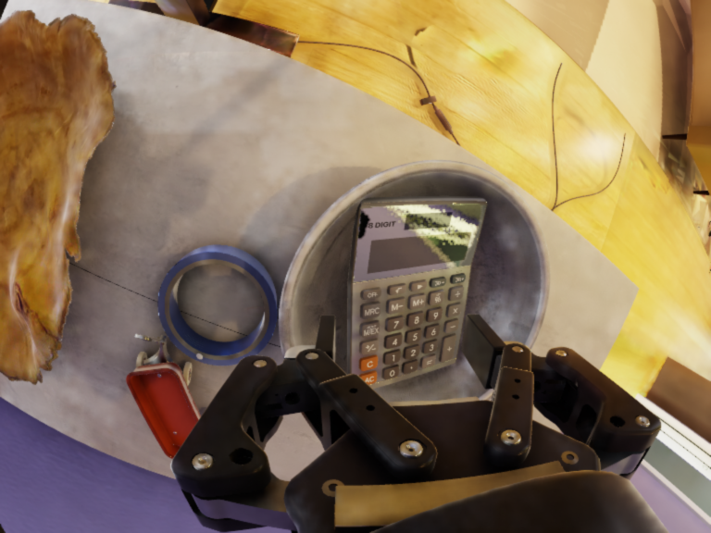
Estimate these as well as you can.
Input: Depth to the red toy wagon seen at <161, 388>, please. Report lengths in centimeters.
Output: about 23.8 centimeters
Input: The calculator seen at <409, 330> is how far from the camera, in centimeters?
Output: about 23.6 centimeters
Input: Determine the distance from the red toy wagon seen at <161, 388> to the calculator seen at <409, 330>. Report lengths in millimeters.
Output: about 211 millimeters
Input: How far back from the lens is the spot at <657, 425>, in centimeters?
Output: about 6.4 centimeters
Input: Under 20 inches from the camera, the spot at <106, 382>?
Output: yes
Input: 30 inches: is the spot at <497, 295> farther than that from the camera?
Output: no
